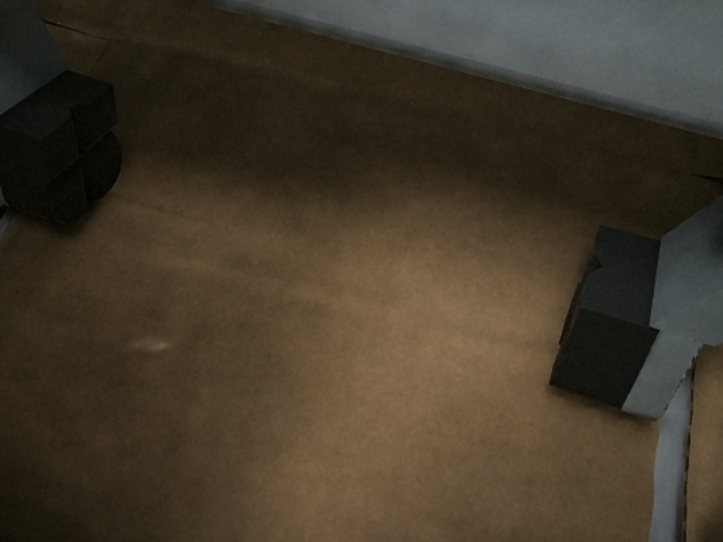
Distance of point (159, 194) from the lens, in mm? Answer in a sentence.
Relative to the camera, point (159, 194) sits at a depth of 132 mm.
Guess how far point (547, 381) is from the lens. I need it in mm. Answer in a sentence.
The camera is separated from point (547, 381) by 113 mm.
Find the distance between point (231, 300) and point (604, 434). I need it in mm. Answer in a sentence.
Between point (231, 300) and point (604, 434), the distance is 57 mm.
